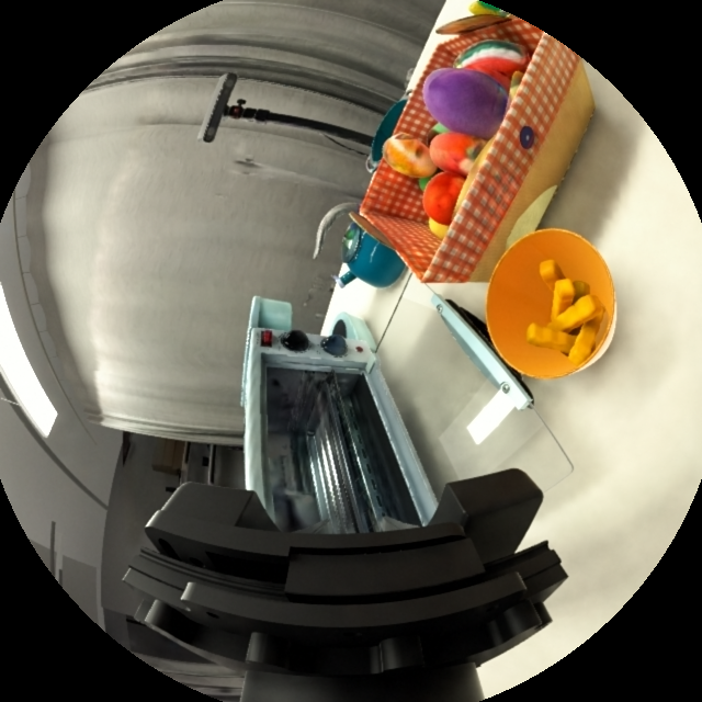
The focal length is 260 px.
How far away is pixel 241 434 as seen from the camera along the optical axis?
1.745m

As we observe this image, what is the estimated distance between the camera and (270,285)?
42.16 inches

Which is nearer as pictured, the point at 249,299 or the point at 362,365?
the point at 362,365

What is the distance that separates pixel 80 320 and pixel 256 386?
148.4cm

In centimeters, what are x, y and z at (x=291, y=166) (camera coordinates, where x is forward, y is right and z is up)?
(80.5, -23.3, 72.1)

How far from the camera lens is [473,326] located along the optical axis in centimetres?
20.2

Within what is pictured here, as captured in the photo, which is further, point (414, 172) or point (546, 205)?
point (414, 172)

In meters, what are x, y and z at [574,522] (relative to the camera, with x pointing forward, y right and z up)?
(0.107, 0.164, -0.126)

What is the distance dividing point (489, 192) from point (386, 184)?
177 mm

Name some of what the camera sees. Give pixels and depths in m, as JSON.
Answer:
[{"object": "yellow fry", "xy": [541, 340], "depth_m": 0.129}, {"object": "purple toy vegetable", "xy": [465, 89], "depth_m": 0.105}]

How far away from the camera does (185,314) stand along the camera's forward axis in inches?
41.92

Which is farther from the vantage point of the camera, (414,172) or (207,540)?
(414,172)

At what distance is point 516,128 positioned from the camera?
91 millimetres

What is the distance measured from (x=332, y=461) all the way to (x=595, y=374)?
0.290 meters

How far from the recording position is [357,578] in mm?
27

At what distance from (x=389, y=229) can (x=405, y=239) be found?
28mm

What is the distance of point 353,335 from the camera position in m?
0.414

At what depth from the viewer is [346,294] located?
1.927 ft
